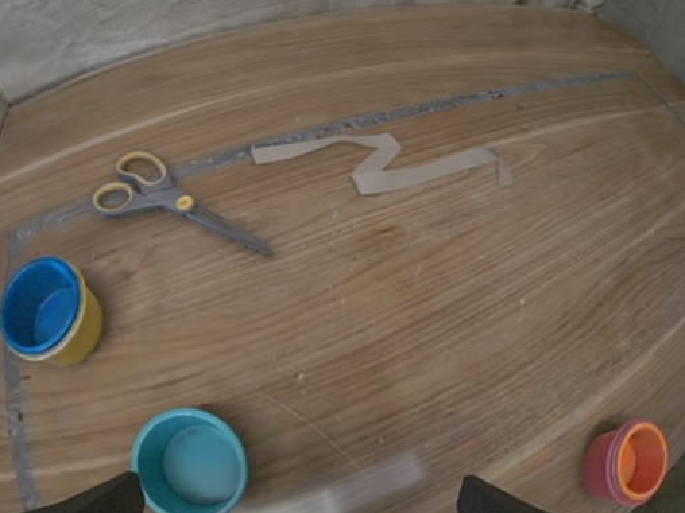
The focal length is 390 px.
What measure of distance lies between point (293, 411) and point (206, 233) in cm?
16.8

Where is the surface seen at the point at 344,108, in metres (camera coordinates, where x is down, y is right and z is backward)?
(-0.166, 0.004, -0.417)

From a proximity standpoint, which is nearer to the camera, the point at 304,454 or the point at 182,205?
the point at 304,454

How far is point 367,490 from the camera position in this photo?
9.27 inches

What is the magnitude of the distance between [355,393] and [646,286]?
33.0 centimetres

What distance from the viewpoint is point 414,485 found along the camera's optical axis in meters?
0.24

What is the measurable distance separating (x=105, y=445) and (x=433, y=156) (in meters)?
0.40

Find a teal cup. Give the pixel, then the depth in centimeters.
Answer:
[190, 490], 21.9 centimeters

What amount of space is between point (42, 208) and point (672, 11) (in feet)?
4.05

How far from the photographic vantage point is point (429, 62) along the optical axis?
1.581ft

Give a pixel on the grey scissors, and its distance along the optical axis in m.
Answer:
(190, 208), 0.321 m

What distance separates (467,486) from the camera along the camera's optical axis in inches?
3.93

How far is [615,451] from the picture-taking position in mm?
210

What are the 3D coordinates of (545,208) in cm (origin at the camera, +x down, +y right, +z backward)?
(-4.8, 21.3, -36.9)

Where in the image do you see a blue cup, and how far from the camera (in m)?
(30, 317), 0.251 m

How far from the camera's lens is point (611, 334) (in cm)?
30.3

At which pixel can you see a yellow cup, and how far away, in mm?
(84, 339), 244 mm

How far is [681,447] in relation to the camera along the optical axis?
247 mm

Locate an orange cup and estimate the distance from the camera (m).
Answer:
[631, 465], 0.229 m

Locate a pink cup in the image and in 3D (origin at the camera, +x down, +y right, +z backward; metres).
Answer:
(600,450), at (0.148, 0.200, -0.229)

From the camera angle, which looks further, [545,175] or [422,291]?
[545,175]

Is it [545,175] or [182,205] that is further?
[545,175]

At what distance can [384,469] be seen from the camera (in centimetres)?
24.4
